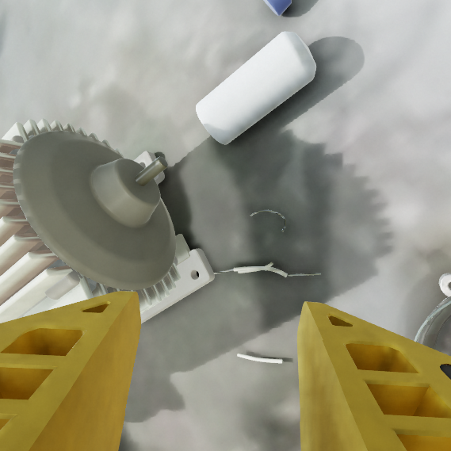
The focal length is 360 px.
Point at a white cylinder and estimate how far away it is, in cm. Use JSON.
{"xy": [237, 115], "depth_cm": 28.7}
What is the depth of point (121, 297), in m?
0.084
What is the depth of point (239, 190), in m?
0.327
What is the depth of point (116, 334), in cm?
7.4
